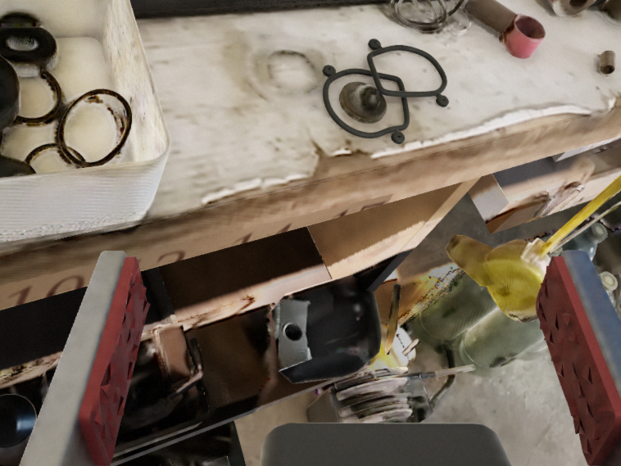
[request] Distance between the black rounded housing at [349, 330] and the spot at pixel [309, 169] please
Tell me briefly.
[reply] Approximately 40.1 cm.
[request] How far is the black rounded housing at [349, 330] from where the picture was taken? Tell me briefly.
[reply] It's 64.7 cm away.
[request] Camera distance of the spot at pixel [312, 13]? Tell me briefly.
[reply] Approximately 31.2 cm.
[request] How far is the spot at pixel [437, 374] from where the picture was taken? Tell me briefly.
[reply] Close to 110.2 cm.
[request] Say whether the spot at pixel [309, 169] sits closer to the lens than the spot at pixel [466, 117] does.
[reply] yep
